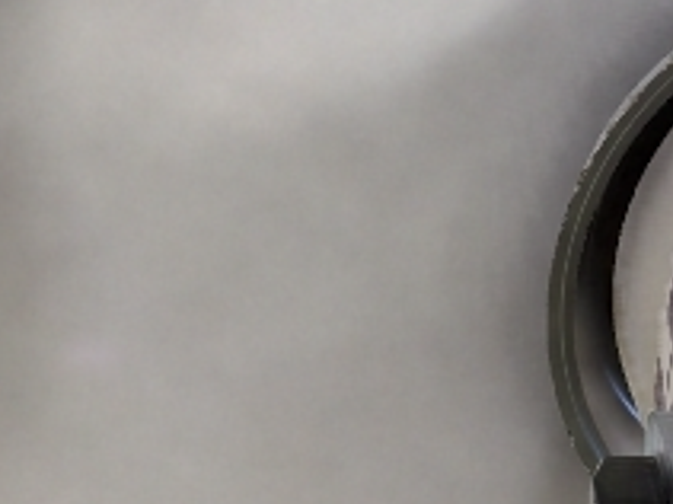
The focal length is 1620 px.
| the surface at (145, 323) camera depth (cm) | 26.2 |
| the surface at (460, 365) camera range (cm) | 26.2 |
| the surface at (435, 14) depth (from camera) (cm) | 24.5 |
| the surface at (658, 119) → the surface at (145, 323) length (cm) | 8.8 |
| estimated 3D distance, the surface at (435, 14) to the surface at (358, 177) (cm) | 2.8 |
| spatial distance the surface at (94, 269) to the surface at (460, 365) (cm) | 6.1 |
